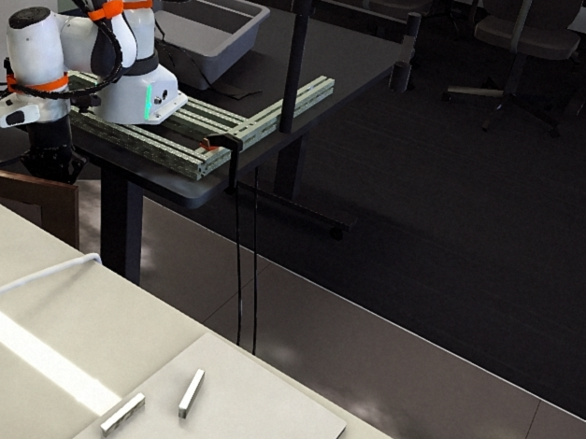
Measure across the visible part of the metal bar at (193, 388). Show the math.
Actual span ≈ 5.8 cm
Opposite edges: (180, 417), (203, 370)
Span in pixels = √((203 - 180)² + (417 - 370)²) = 52 px
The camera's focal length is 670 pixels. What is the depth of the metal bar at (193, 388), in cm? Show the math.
Distance = focal length · actual span / span in pixels = 670 · 5.8 / 52 = 74.7 cm
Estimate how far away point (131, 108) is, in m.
1.411
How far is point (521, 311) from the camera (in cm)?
225.5
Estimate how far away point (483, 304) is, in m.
2.266
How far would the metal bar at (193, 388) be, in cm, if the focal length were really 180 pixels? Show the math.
Distance = focal length · actual span / span in pixels = 180 · 5.8 / 52 = 20.1 cm
